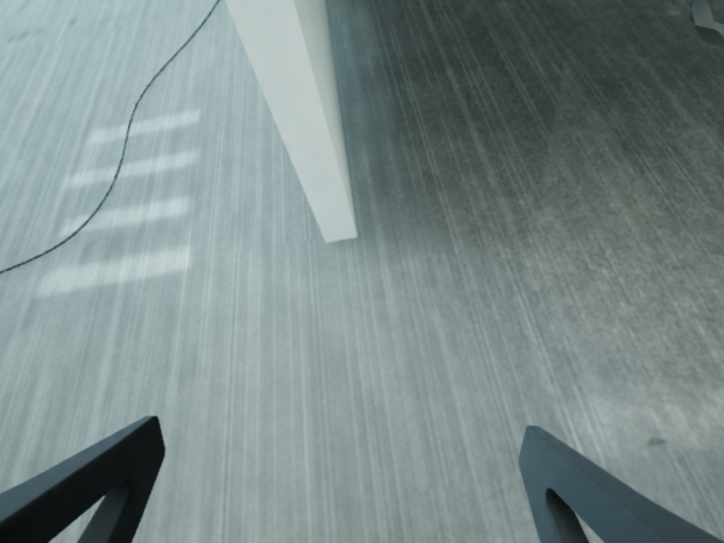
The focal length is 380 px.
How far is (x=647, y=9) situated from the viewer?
797mm

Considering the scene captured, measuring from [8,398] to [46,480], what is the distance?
0.723 m

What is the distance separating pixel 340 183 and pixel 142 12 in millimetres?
1065

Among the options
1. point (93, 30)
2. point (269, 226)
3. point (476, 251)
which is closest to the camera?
point (476, 251)

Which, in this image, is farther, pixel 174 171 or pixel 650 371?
pixel 174 171

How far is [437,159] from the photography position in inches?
26.96

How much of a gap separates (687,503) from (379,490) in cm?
33.5

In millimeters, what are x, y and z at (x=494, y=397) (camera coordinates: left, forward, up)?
(-170, 486, -162)

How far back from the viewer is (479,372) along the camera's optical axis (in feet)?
1.647

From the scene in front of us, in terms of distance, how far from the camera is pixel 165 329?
599mm

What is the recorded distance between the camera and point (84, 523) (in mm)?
482

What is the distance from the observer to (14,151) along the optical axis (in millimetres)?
873

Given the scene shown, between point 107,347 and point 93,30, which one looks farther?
point 93,30

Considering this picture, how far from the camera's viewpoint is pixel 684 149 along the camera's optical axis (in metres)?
0.622

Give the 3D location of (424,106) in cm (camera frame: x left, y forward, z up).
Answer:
(-12.6, 75.4, 32.9)

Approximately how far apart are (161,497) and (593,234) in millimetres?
706

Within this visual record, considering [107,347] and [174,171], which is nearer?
[107,347]

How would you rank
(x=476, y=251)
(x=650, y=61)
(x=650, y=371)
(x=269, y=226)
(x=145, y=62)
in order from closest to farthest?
(x=650, y=371) < (x=476, y=251) < (x=269, y=226) < (x=650, y=61) < (x=145, y=62)

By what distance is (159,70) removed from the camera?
936 mm

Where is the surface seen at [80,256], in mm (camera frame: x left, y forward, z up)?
(520, 695, 27)

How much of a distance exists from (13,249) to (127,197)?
23.3cm

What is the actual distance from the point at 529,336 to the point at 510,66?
0.576 meters

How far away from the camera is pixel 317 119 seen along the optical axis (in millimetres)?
418
